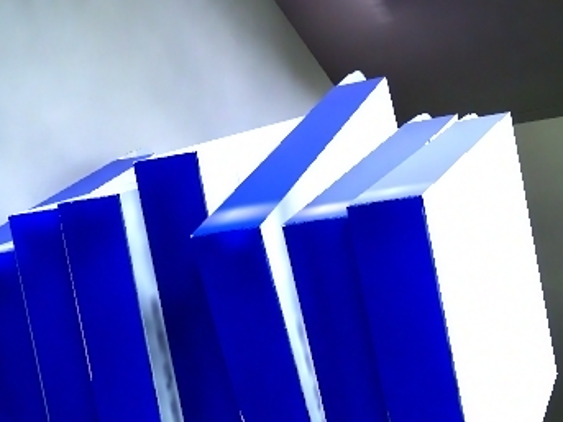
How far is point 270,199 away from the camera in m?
0.309

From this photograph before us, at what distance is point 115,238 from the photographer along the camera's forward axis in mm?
307

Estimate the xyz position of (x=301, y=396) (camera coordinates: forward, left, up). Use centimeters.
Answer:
(30.3, -0.5, -4.8)

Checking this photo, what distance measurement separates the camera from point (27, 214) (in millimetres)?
321

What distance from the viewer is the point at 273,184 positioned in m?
0.322

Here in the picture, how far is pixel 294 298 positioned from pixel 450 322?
41mm

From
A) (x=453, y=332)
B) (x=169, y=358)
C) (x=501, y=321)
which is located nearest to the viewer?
(x=453, y=332)

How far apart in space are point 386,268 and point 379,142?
12.0 centimetres

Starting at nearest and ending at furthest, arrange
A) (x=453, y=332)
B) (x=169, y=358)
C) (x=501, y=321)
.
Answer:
(x=453, y=332)
(x=169, y=358)
(x=501, y=321)

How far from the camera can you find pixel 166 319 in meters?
0.318

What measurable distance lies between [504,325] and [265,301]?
0.314ft

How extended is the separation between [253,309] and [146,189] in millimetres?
46

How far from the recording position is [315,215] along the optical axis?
30.5 cm

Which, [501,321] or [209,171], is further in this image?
[501,321]

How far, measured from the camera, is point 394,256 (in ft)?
0.950

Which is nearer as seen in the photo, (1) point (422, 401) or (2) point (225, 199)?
(1) point (422, 401)

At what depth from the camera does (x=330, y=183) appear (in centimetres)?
34.7

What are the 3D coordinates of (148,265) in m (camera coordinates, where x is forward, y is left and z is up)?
(0.315, 0.036, -0.015)

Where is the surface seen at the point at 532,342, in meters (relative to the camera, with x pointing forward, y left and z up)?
(0.400, -0.085, -0.044)

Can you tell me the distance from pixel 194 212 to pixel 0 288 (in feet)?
0.211

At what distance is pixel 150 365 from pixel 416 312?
7.3cm

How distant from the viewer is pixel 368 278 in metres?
0.293
